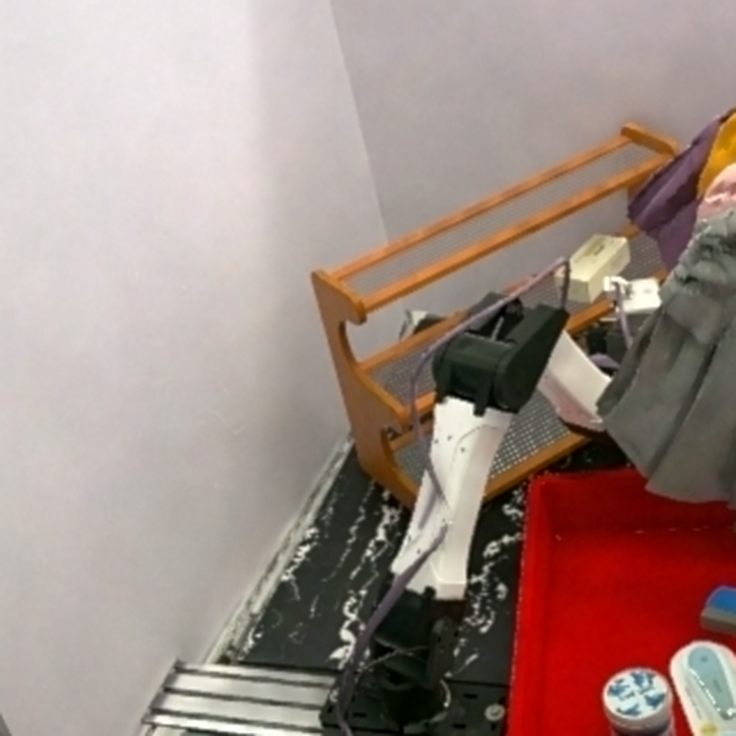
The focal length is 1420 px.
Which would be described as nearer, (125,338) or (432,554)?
(432,554)

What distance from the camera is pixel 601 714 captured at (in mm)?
1439

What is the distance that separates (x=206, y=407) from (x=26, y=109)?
44.5cm

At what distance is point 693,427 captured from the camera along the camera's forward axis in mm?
1416

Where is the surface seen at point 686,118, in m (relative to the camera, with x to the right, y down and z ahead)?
(0.419, -0.328, 1.843)

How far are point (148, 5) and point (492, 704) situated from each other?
2.740 feet

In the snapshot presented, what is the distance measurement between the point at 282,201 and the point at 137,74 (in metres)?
0.33

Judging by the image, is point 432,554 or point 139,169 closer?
point 432,554

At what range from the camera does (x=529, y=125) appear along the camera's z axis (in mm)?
1930

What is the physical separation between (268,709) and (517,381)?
0.46 metres

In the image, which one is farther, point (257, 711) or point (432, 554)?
point (257, 711)

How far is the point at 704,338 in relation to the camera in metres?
1.36

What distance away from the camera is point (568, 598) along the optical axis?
5.204ft

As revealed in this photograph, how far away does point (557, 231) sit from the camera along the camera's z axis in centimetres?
201.3

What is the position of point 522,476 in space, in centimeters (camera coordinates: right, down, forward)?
(19.2, 13.4, 175.9)

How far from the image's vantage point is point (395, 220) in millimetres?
2105

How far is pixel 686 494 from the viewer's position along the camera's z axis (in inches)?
57.99
